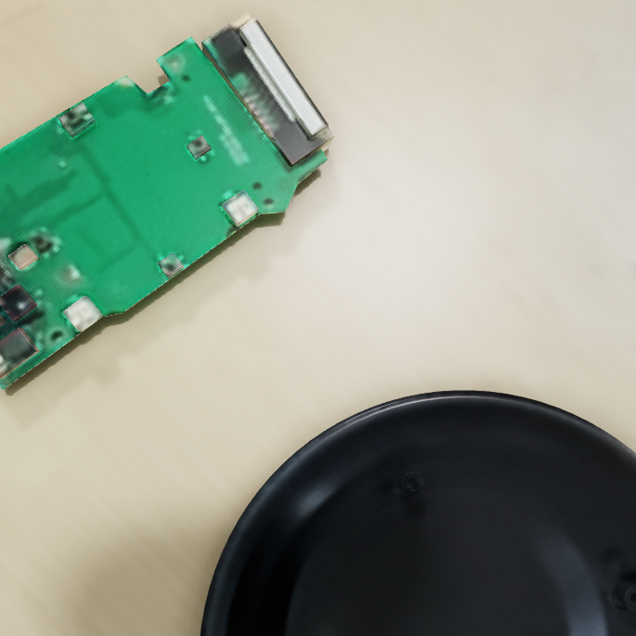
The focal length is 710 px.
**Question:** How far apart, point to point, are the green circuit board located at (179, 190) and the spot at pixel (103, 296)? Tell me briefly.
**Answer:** Roughly 3.7 centimetres in a straight line.

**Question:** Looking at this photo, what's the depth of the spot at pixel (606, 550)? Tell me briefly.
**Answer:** I'd estimate 20.7 centimetres.

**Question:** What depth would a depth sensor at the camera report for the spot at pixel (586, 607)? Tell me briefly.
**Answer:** 20.6 centimetres from the camera.

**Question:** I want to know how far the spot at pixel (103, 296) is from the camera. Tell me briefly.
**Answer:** Roughly 20.0 centimetres from the viewpoint.

